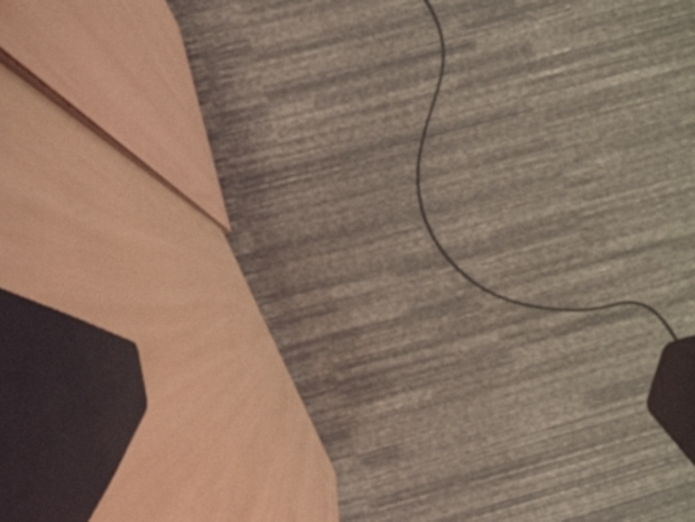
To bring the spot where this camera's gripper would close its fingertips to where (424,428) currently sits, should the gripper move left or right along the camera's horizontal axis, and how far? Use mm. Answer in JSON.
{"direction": "right", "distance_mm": 126}

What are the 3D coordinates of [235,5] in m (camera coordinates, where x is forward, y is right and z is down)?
(0.936, -0.209, -0.474)

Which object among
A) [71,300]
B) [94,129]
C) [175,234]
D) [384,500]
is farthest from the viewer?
[384,500]

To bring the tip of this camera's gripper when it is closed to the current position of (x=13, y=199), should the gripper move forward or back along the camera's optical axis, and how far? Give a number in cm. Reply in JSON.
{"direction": "forward", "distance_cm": 13.8}

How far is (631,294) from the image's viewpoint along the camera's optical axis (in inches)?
36.36

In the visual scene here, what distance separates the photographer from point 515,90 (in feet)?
3.107

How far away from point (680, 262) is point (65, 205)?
1.005m

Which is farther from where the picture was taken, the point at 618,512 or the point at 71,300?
the point at 618,512

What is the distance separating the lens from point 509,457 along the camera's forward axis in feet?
2.912

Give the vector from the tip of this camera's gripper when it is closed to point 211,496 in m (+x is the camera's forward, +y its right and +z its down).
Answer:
(0.199, -0.081, 0.112)

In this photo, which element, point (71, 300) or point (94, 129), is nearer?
point (71, 300)

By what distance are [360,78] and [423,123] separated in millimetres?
142

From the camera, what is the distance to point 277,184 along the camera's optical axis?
0.910 meters

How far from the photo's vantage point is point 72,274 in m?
0.233

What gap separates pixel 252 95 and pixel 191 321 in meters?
0.634

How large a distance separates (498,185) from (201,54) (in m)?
0.596

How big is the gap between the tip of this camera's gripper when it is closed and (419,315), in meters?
0.840

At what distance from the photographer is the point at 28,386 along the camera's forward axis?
0.046 meters

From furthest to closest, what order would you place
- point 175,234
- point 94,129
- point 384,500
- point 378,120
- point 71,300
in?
point 378,120 > point 384,500 > point 175,234 > point 94,129 > point 71,300

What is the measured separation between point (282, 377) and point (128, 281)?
1.523 feet

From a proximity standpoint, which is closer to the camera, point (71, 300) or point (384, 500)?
point (71, 300)

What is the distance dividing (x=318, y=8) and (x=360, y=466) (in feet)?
2.725

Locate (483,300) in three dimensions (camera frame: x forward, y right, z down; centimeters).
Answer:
(91.0, 24.1, 7.1)

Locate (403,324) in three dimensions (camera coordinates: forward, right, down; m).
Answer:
(0.899, 0.099, 0.112)

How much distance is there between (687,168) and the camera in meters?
0.949

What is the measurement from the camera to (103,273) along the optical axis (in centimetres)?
27.0

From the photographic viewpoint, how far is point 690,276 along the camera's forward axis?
932mm
